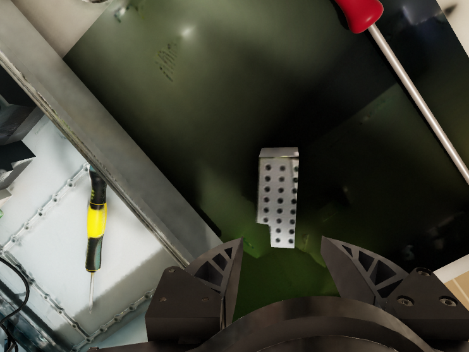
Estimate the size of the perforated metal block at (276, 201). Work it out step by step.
True size ≈ 7.8 cm
Endpoints: (274, 246), (279, 147)
Apparent size = √((279 - 274)² + (246 - 147)²) = 99 px
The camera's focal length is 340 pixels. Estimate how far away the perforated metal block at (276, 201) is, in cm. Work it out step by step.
Depth = focal length × true size / apparent size = 340 × 7.8 / 99 = 26.8 cm
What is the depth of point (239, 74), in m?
0.260
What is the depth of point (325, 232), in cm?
29.8
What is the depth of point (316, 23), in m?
0.243
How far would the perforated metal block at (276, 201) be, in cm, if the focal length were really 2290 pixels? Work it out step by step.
Depth = focal length × true size / apparent size = 2290 × 7.8 / 99 = 180.4 cm
